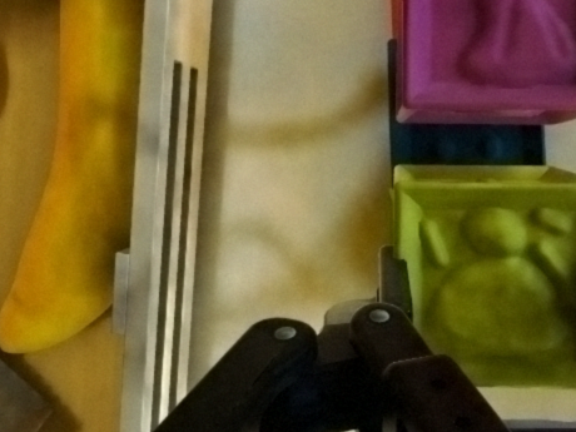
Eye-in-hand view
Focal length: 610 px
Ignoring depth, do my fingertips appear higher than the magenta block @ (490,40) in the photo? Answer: No
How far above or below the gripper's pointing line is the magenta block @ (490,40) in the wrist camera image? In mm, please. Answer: Up 65 mm
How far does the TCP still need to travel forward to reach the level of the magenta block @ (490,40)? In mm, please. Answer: 9 mm
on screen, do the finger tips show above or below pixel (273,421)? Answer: Above
